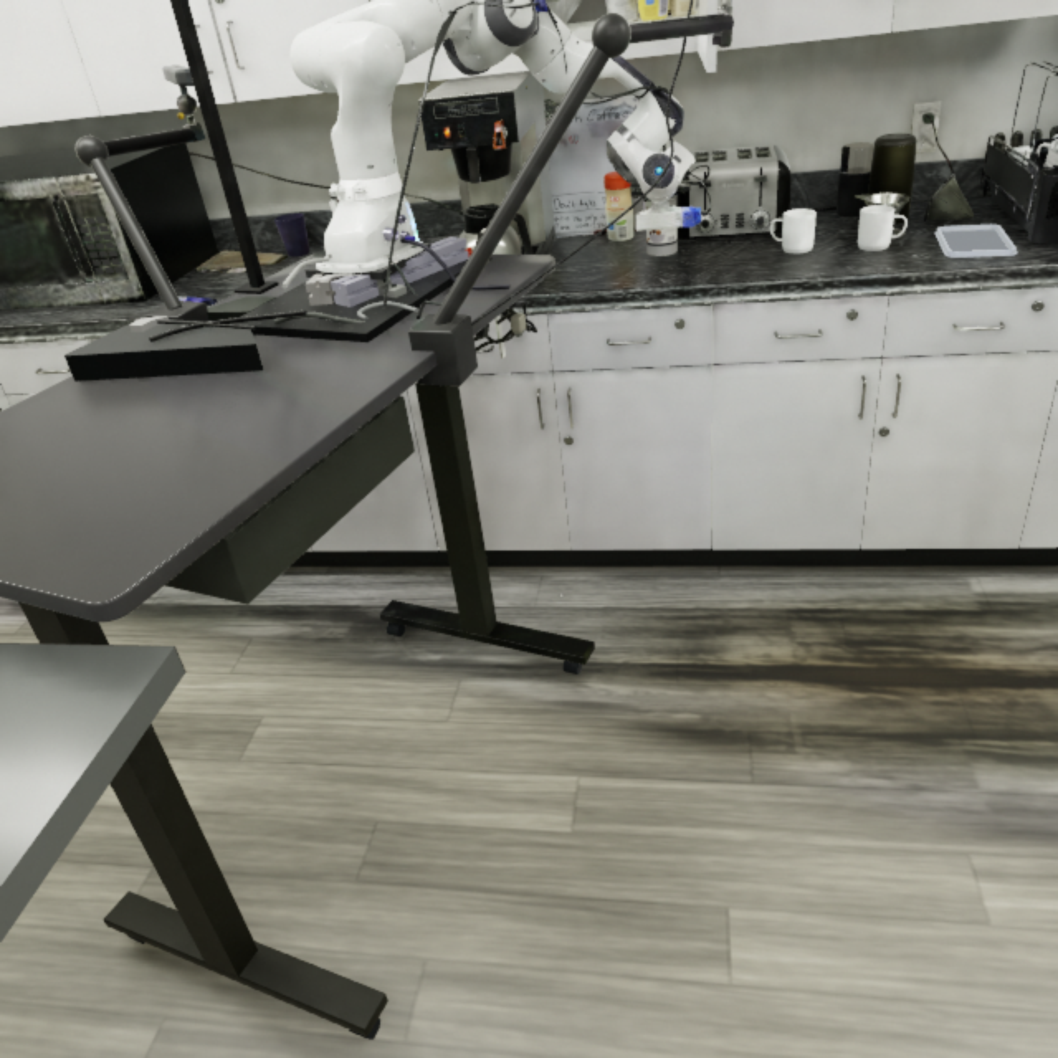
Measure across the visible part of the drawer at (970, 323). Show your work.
Actual span ≈ 15.5 cm
Edges: (969, 289), (971, 353)
Span in the image = sqrt((971 - 969)^2 + (353 - 289)^2) = 64 px
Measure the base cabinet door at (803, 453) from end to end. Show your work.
Actual span ≈ 39.7 cm
Edges: (712, 453), (871, 453)
Span in the image = 871 - 712 = 159 px
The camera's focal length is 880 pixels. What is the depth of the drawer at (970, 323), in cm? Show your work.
Distance = focal length * actual span / span in the image = 880 * 15.5 / 64 = 213.1 cm
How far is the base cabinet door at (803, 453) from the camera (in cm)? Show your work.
Distance = focal length * actual span / span in the image = 880 * 39.7 / 159 = 219.7 cm
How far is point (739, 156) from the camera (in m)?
2.408
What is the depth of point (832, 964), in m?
1.572
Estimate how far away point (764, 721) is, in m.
2.071
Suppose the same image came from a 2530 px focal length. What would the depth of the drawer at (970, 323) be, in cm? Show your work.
Distance = focal length * actual span / span in the image = 2530 * 15.5 / 64 = 612.7 cm
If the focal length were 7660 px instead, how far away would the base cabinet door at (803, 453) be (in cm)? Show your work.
Distance = focal length * actual span / span in the image = 7660 * 39.7 / 159 = 1912.6 cm
